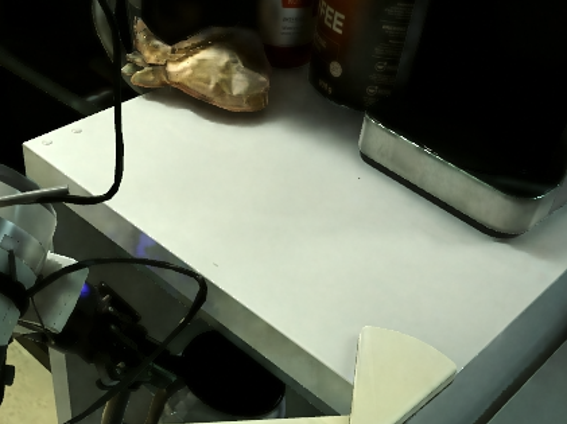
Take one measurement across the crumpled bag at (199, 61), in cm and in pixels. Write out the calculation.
Real span ≈ 16.4 cm
Endpoints: (128, 54), (271, 70)
Span in the image = √((271 - 128)² + (70 - 54)²) = 144 px
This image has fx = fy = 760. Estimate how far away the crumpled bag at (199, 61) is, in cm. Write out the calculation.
Distance from the camera = focal length × real span / span in the image = 760 × 16.4 / 144 = 86.6 cm
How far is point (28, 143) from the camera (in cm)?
78.1
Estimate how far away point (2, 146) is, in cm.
192.6
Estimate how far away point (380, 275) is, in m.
0.66
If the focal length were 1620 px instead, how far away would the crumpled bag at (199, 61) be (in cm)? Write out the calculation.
Distance from the camera = focal length × real span / span in the image = 1620 × 16.4 / 144 = 184.5 cm
